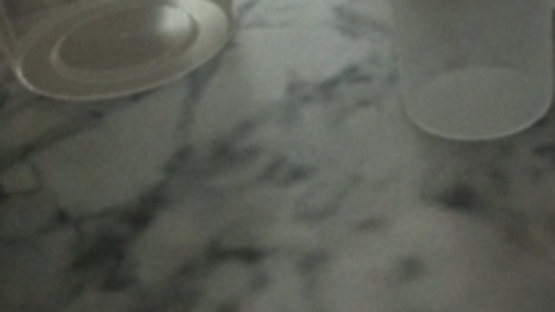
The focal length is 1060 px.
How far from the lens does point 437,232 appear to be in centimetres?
27.7

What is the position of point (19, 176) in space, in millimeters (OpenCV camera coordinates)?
(-81, 6, 332)

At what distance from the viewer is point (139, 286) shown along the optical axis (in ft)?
0.912

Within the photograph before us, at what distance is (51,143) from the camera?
34.4 centimetres

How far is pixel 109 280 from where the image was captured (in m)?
0.282

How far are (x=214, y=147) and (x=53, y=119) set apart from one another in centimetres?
6.5

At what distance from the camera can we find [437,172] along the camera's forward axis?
29.8 cm

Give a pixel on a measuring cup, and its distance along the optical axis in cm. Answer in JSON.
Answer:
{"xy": [455, 71], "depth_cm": 29.3}

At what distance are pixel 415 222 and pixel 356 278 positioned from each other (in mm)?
26

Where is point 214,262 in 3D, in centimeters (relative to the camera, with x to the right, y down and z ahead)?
(-1.7, 2.8, 28.1)

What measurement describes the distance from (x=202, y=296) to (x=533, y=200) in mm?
91

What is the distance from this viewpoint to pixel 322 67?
1.171ft

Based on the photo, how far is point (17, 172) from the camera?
1.095ft

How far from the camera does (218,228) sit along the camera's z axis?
29.3cm
